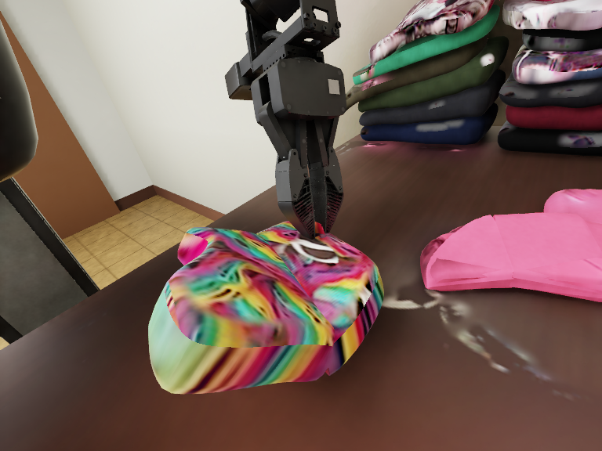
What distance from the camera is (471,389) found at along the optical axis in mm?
206

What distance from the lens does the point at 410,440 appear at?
186 millimetres

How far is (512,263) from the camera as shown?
265mm

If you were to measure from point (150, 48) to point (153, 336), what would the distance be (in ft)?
6.866

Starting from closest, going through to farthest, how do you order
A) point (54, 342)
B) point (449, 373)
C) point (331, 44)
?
point (449, 373) → point (54, 342) → point (331, 44)

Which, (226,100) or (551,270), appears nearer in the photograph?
(551,270)

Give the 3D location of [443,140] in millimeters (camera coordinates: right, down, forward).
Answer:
(320, -191, 617)

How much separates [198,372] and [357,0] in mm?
987

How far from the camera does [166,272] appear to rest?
398 mm

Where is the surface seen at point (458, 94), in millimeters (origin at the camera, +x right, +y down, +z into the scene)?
(324, -269, 562)

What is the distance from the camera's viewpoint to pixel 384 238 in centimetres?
37.8

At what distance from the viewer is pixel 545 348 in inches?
8.72

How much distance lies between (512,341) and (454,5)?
1.780ft

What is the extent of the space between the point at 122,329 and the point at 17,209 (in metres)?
0.309

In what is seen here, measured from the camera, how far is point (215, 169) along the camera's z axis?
188.4 centimetres

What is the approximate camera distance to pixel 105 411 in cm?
23.9

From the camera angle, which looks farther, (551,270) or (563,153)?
(563,153)
